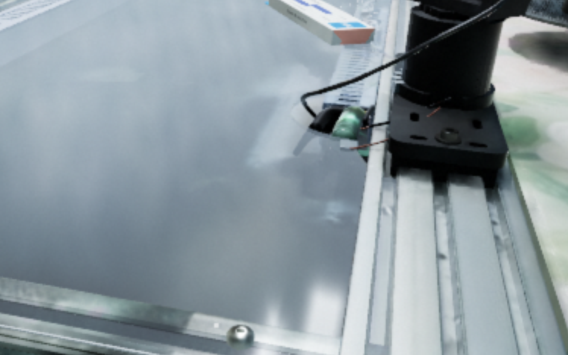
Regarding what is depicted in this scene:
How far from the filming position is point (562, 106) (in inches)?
21.36

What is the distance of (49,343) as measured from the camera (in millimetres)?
260

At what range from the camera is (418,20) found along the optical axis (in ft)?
1.480

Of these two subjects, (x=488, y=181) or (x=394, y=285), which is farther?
(x=488, y=181)

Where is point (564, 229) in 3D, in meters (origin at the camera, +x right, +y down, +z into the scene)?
(0.148, 0.028, 0.365)

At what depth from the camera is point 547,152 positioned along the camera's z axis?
45.8 centimetres

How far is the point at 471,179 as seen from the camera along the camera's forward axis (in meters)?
0.412

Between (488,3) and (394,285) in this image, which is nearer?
(394,285)

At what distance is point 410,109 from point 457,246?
13.7 centimetres

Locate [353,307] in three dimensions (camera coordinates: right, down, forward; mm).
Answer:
(29, 56, 291)

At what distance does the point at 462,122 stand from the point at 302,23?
1.094ft

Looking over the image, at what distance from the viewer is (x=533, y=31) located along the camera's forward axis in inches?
30.42

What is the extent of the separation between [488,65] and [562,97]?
5.58 inches

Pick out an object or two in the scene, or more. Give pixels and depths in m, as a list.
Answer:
- white rectangular box (313, 17): 0.709 m

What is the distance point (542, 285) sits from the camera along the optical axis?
316mm

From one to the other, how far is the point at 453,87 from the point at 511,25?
39.1 centimetres

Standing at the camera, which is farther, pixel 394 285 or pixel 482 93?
pixel 482 93

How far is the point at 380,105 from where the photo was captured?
0.520m
